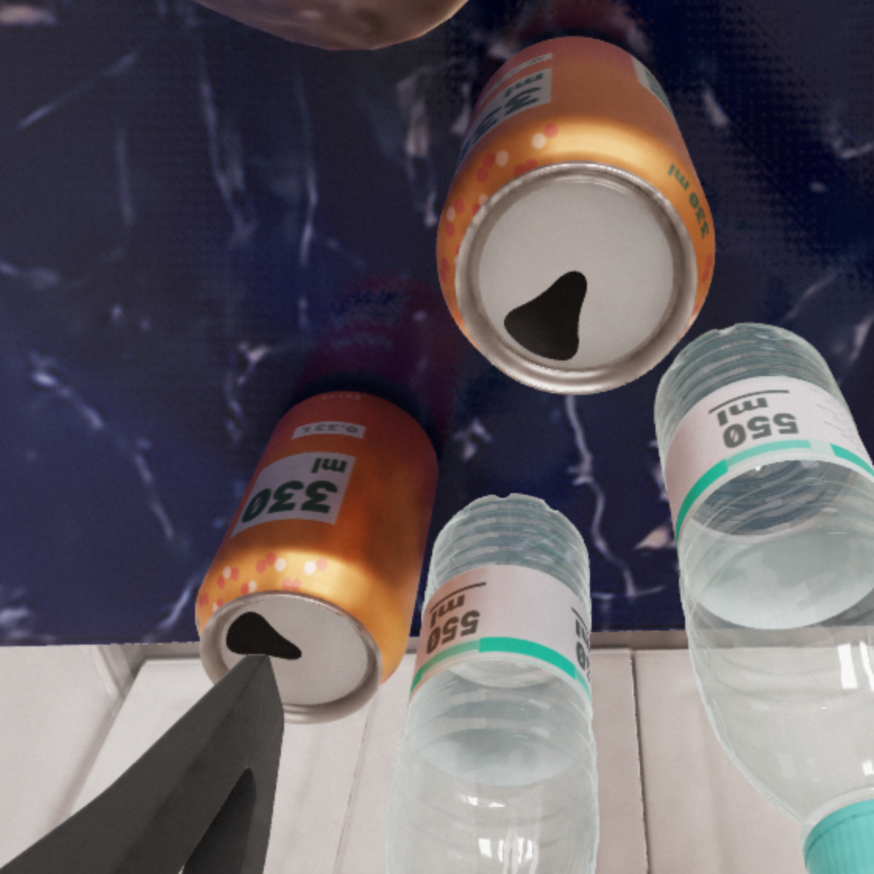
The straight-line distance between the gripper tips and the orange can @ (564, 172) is 121 mm.
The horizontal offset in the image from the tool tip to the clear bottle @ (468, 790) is 28 mm to the left.
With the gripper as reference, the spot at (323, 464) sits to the left.
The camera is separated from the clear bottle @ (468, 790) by 262 mm.
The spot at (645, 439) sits 249 mm from the gripper's fingertips.
